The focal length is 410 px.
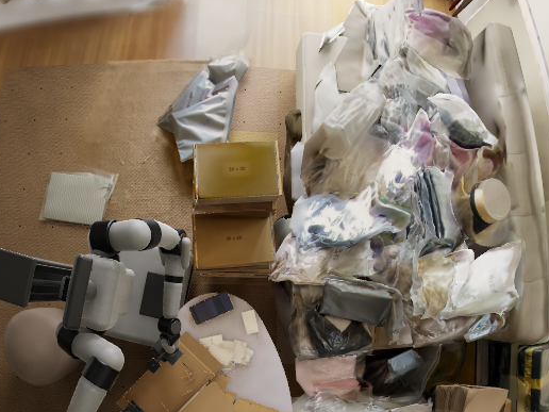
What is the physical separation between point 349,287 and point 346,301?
0.285ft

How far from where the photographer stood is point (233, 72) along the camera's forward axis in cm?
220.1

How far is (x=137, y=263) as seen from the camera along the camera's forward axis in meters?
1.79

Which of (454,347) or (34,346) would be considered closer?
(34,346)

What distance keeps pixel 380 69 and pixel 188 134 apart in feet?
3.25

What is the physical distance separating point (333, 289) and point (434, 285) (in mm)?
401

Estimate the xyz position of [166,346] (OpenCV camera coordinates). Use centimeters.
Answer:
(-37.3, 47.6, 133.0)

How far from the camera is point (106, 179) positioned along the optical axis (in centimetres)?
203.1

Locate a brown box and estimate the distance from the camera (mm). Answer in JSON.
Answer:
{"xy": [258, 169], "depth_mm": 1446}

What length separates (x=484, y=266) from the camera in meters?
1.47

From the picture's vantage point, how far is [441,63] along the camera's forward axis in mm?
1740

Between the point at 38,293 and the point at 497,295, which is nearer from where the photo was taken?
the point at 38,293

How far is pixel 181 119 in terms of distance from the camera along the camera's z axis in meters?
2.06

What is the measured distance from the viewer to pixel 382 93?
1.78 metres

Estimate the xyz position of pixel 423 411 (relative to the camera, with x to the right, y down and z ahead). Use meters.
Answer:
(0.627, 0.862, 1.517)

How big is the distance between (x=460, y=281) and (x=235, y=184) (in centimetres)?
90.5

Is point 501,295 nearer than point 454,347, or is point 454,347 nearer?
point 501,295

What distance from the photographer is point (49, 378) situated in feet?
5.04
